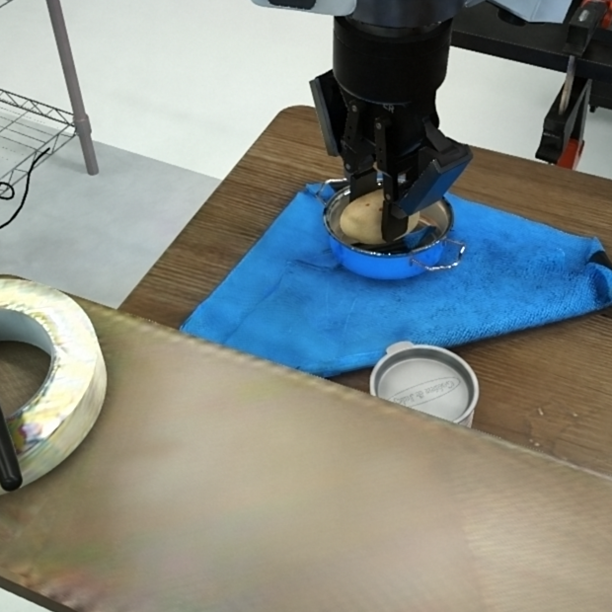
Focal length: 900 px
Input: Which is further off, the cream tape roll at 19,305 or the potato at 368,212?
Output: potato
Input: Which is further off, the blue pot at 399,265 or point 388,395?
Output: blue pot at 399,265
Input: Which is further off, point 23,485 or point 577,26?
Output: point 577,26
Input: Which is further off, point 172,280 or point 18,277?
Output: point 172,280
Input: Which is further off, point 196,245 or point 550,385?
Output: point 196,245
Input: Can you measure the blue pot at 399,265 to the cream tape roll at 19,305? I need it in centimetres. Leave out the unit.
Output: 28.9
